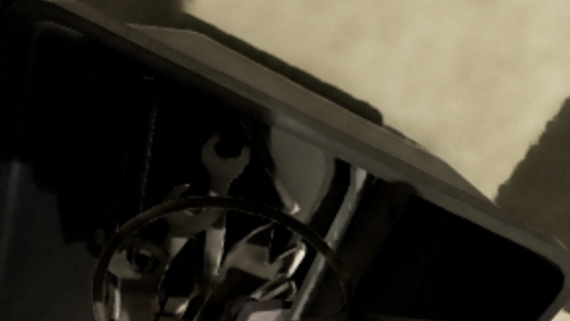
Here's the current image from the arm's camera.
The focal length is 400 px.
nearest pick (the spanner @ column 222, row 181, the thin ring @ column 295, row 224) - The thin ring
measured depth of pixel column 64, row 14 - 111 millimetres
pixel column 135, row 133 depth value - 188 millimetres
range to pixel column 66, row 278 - 193 millimetres
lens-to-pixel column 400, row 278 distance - 208 millimetres
